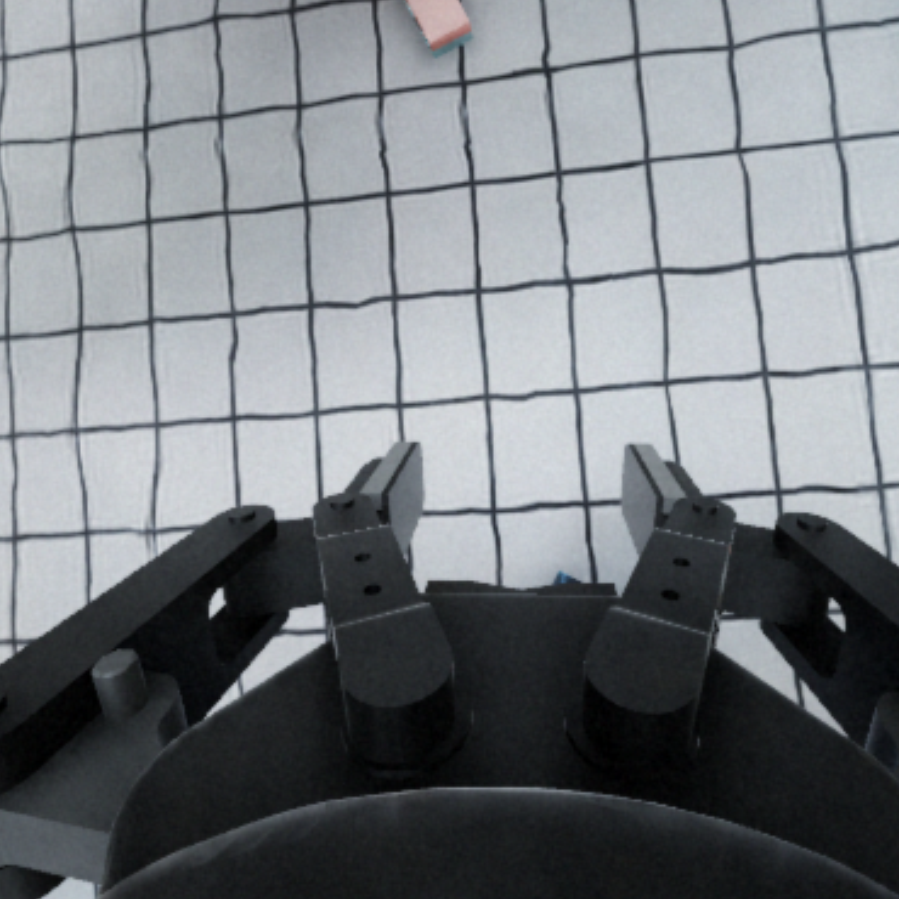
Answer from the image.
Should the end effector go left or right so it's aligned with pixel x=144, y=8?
Left
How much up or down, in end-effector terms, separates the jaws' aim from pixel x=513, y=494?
1.4 inches down
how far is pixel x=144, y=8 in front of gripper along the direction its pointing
Around 6.3 inches
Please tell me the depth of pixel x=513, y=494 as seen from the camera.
Around 8.9 inches
